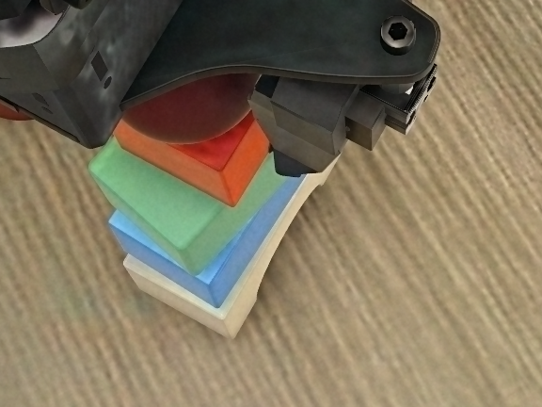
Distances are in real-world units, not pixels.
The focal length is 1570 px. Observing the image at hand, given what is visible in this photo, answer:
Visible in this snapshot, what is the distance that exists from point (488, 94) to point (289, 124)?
183 millimetres

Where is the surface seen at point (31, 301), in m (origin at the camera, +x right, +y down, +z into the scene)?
(-0.064, 0.026, 0.421)

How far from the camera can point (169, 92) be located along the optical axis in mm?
287

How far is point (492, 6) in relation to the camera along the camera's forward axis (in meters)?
0.435

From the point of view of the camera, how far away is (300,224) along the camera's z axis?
0.422 metres

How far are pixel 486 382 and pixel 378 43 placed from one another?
0.194 metres

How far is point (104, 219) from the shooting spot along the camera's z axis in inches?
16.76

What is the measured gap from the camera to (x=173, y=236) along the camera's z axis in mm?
334

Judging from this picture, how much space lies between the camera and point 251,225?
367mm

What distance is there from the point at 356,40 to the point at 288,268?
192 mm

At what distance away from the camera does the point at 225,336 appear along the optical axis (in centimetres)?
41.5

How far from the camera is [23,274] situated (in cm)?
42.3

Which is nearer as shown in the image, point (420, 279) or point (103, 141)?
point (103, 141)

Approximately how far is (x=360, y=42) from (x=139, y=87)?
3.3cm

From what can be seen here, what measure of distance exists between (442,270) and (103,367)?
0.093 metres

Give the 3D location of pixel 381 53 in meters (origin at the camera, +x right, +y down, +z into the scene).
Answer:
(0.016, -0.022, 0.232)

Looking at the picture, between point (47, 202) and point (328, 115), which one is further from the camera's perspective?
point (47, 202)

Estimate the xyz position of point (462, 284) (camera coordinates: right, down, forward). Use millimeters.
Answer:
(51, 21, 415)

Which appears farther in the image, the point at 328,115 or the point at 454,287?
the point at 454,287

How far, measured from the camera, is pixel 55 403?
41.4 centimetres

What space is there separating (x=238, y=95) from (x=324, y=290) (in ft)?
0.435
